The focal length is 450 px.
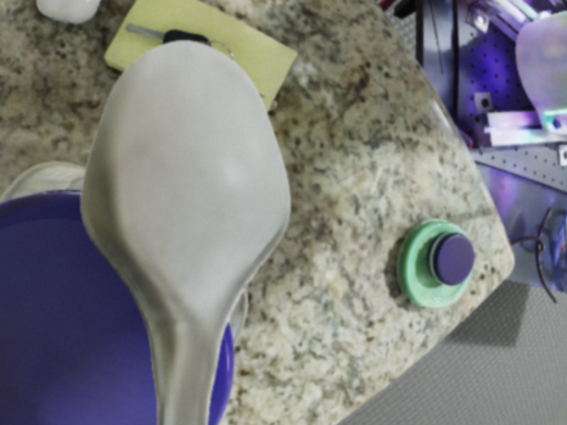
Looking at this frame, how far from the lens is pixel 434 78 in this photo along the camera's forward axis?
615 mm

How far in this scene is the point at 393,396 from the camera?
4.868 ft

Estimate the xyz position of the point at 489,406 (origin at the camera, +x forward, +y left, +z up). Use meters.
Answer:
(1.631, -0.909, -0.753)

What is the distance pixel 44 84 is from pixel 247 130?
25.9 cm

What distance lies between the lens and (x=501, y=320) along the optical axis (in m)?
1.607

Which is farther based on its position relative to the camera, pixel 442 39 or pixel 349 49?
pixel 442 39

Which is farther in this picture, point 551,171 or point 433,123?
point 551,171

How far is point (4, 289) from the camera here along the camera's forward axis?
0.374ft

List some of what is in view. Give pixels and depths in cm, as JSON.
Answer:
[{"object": "white spoon", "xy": [187, 227], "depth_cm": 6.9}]

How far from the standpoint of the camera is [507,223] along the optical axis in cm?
66.6

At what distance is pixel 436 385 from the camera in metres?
1.535

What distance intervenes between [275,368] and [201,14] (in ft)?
0.850

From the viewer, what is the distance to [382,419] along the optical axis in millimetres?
1480

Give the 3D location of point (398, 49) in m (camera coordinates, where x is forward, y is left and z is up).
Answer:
(0.341, -0.098, 0.129)

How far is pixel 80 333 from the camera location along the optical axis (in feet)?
0.398

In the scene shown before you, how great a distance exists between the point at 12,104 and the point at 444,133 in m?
0.333

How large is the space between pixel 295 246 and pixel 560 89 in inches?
18.42

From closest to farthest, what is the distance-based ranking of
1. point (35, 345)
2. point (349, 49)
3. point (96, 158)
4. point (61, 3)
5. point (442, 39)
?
point (96, 158) < point (35, 345) < point (61, 3) < point (349, 49) < point (442, 39)
